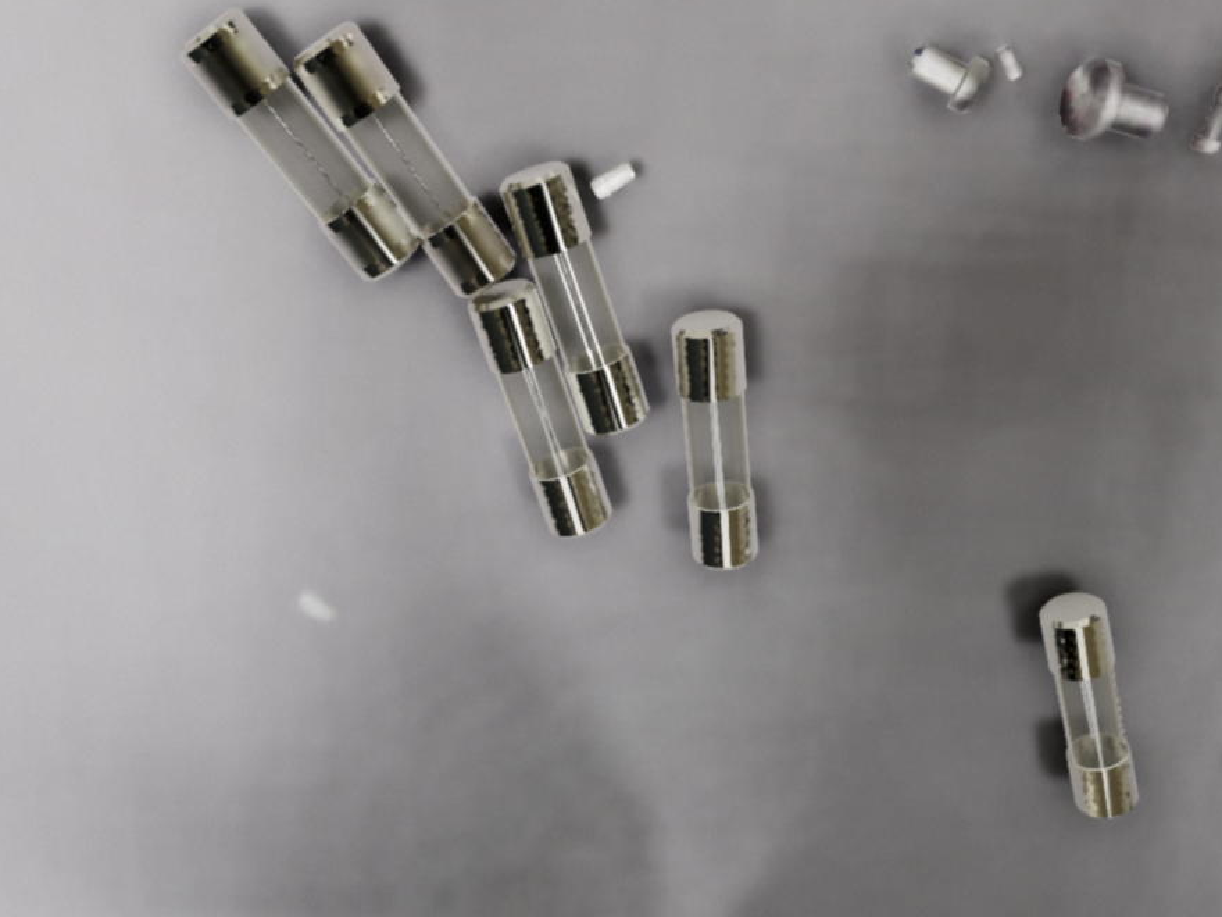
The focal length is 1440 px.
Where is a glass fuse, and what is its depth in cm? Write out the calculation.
Position in the image: (404, 146)
Edges: (319, 38), (492, 285)
Apparent span = sqrt((492 - 319)**2 + (285 - 38)**2) = 302 px
Physical span ~ 2.0 cm
Distance = focal length * physical span / apparent span = 1440 * 2.0 / 302 = 9.5 cm
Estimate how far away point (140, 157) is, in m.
0.101
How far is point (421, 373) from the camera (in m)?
0.110
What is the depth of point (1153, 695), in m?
0.121
